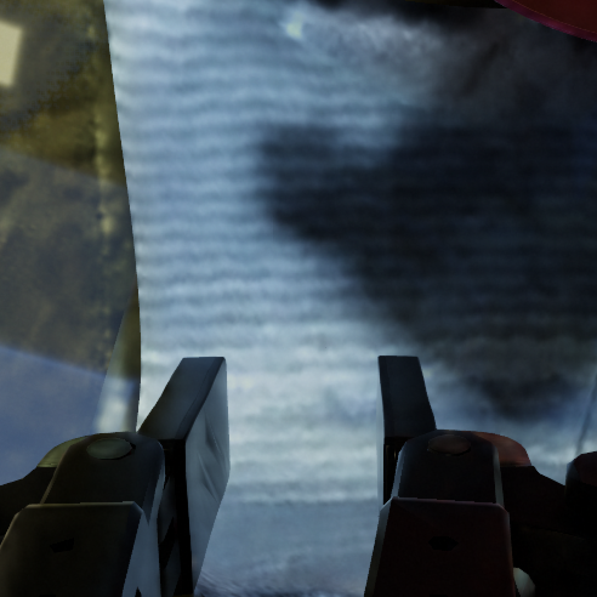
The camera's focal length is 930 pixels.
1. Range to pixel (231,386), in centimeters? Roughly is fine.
27 cm
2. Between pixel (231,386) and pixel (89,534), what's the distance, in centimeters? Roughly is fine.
19 cm
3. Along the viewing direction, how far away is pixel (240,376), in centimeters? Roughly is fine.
27 cm
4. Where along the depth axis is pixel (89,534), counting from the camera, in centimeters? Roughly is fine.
8 cm
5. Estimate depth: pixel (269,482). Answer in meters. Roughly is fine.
0.28 m
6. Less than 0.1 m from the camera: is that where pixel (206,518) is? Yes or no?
No
